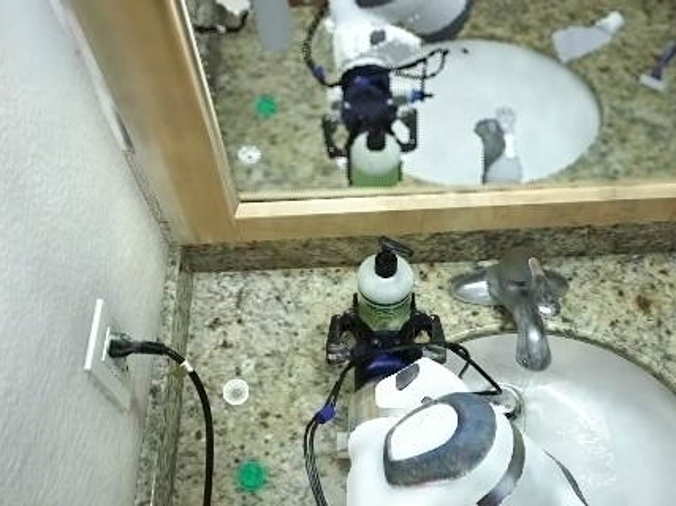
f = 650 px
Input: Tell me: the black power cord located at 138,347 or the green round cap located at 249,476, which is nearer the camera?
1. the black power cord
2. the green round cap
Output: 1
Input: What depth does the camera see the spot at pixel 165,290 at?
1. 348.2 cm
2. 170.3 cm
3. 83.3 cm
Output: 3
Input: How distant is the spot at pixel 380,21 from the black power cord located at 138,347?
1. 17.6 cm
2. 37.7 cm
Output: 2
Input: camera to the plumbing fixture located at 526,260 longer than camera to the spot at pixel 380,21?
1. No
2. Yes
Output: 2
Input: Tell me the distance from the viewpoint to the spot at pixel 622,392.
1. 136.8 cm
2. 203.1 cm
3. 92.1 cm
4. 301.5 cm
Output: 3
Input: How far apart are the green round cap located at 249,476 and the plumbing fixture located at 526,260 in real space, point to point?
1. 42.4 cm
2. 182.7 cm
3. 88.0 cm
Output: 1
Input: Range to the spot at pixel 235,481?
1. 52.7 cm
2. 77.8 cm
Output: 2
